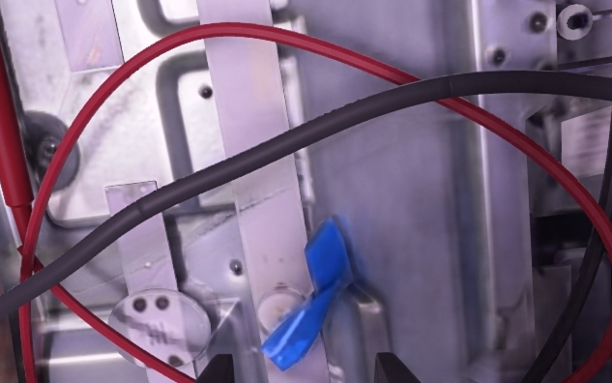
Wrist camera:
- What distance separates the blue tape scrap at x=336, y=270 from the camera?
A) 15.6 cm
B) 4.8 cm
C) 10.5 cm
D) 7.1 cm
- A)
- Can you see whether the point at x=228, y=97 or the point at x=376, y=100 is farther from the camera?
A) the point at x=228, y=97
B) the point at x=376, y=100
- A)
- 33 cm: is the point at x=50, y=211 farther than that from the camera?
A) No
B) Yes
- A)
